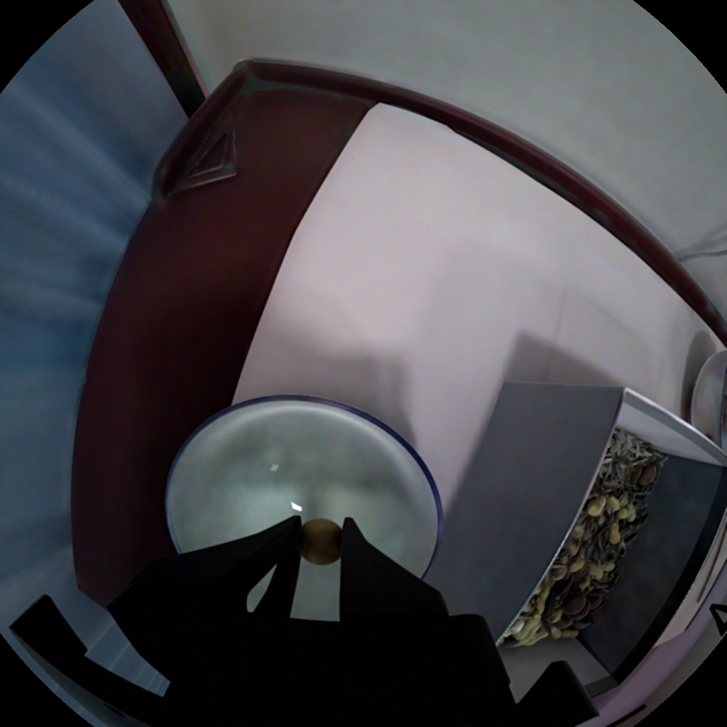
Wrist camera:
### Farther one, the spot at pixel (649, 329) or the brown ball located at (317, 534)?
the spot at pixel (649, 329)

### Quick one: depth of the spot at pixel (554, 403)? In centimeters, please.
~14.1 centimeters

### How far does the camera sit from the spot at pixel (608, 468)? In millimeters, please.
~178 millimeters

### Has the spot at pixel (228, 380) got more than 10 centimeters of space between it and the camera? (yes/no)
yes

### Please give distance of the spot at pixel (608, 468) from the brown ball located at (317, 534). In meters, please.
~0.219 meters

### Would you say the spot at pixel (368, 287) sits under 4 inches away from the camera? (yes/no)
no

